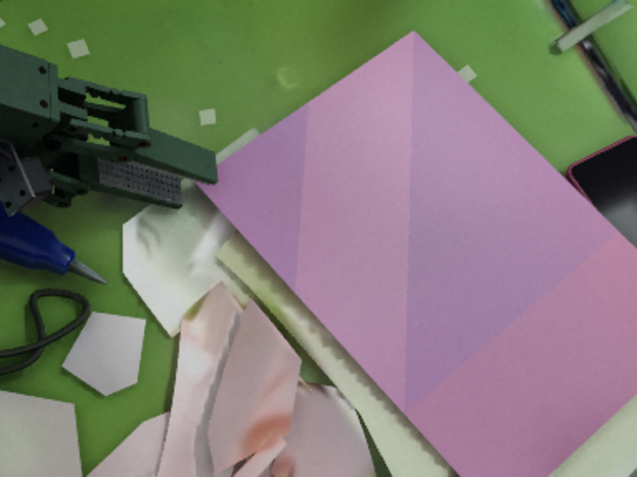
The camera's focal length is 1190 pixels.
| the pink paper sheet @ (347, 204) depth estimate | 0.811 m |
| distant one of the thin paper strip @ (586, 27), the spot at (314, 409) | the thin paper strip @ (586, 27) |
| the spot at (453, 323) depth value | 0.784 m |
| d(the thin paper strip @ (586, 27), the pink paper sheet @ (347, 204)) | 0.257 m |
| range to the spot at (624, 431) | 0.778 m |
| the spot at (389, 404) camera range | 0.760 m |
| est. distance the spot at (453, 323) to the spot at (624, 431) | 0.130 m |
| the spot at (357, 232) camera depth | 0.803 m |
